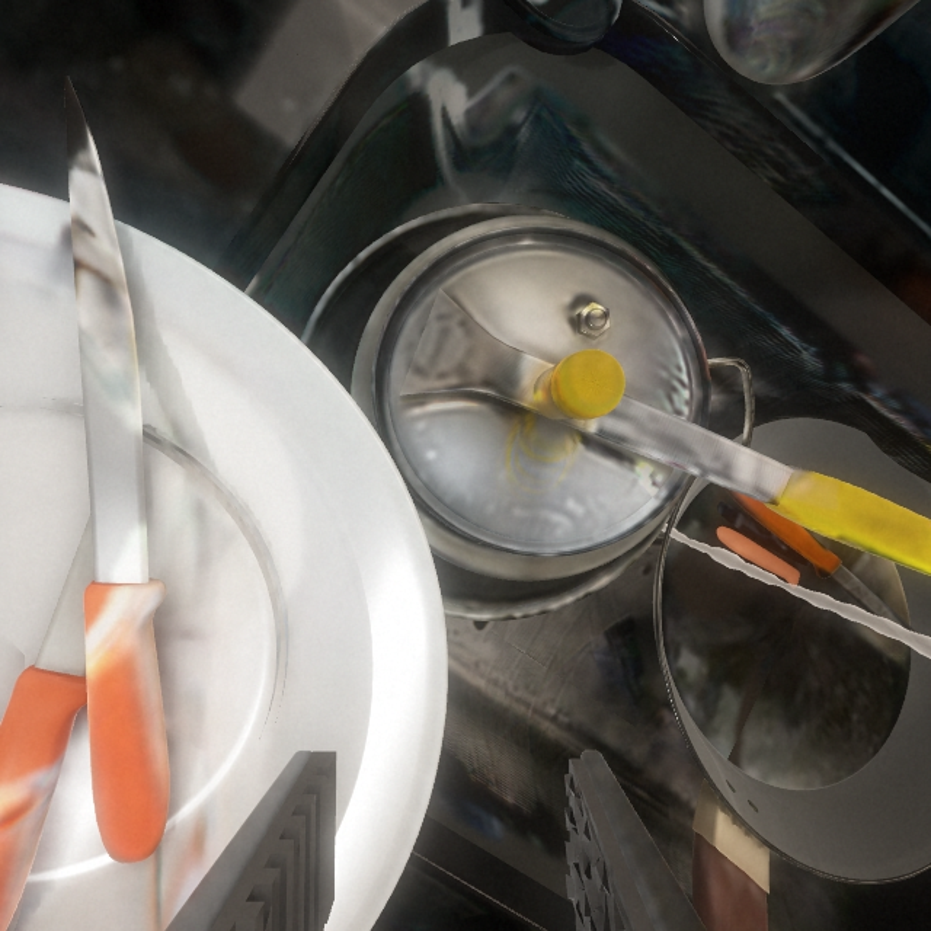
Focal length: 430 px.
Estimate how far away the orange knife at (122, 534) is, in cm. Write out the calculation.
True size ≈ 17.5 cm
Edges: (110, 202), (134, 862)
Size in pixels = sqrt((134 - 110)^2 + (862 - 202)^2) = 660 px
Distance = focal length * true size / size in pixels = 430 * 17.5 / 660 = 11.4 cm
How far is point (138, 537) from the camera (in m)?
0.109
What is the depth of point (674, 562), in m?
0.286
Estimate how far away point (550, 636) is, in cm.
33.9
